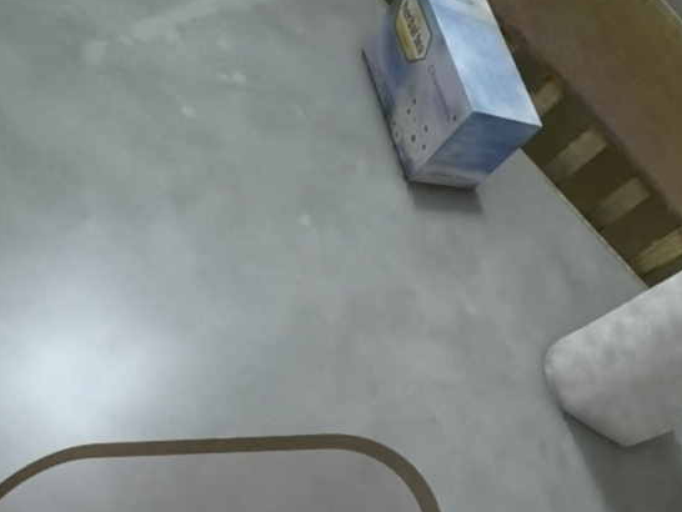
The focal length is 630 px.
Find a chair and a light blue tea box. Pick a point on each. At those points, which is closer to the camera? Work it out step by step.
Chair: at (657, 61), depth ≈ 54.1 cm
Light blue tea box: at (440, 124), depth ≈ 42.4 cm
Compare the depths: 42.4 < 54.1
Answer: light blue tea box
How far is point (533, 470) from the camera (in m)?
0.397
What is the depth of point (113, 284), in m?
0.299
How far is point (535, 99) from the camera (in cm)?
59.2
